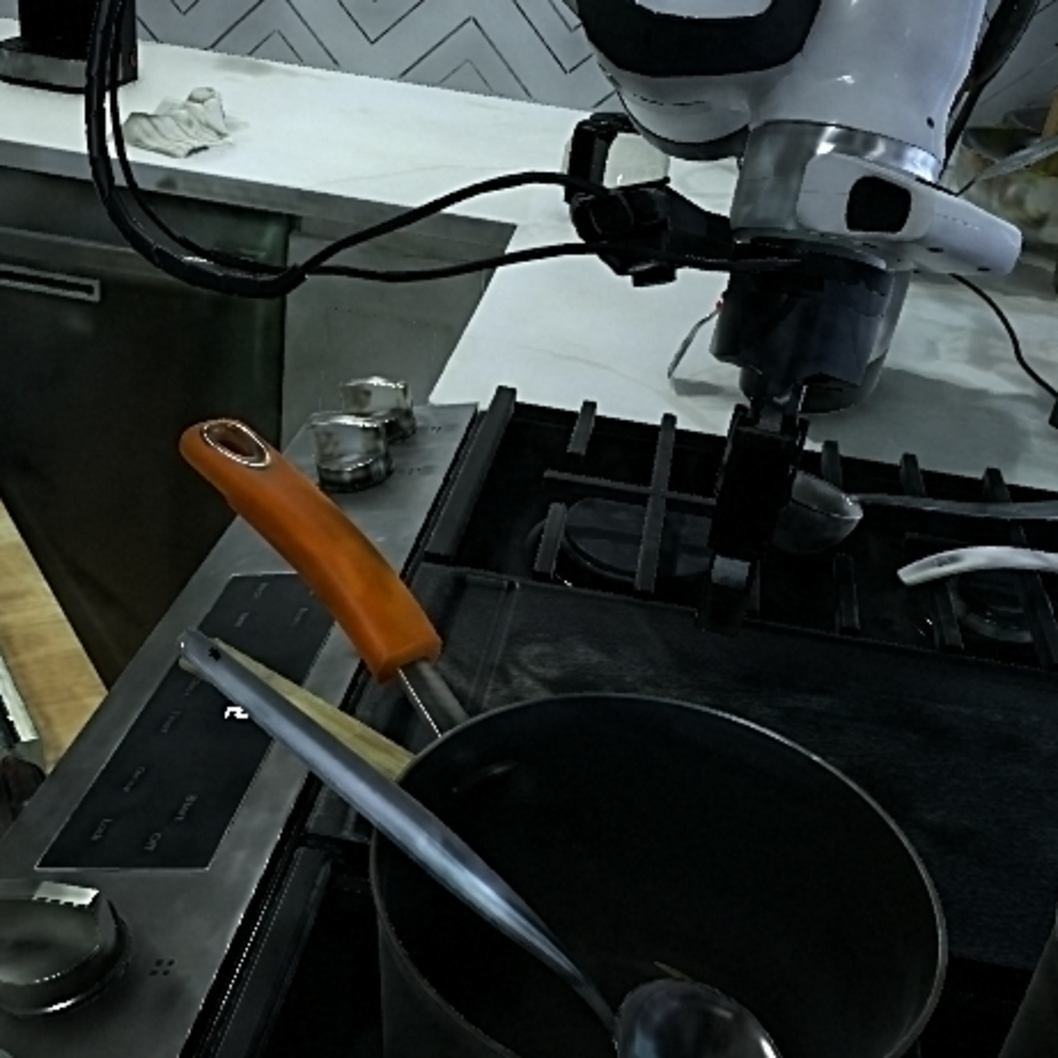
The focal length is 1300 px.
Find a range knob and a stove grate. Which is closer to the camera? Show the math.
Range knob: pixel (40, 944), depth ≈ 49.6 cm
Stove grate: pixel (441, 535), depth ≈ 76.0 cm
Depths: 49.6 < 76.0
Closer to the camera: range knob
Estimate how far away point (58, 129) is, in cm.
152.3
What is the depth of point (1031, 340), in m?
1.299
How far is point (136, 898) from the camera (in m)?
0.538
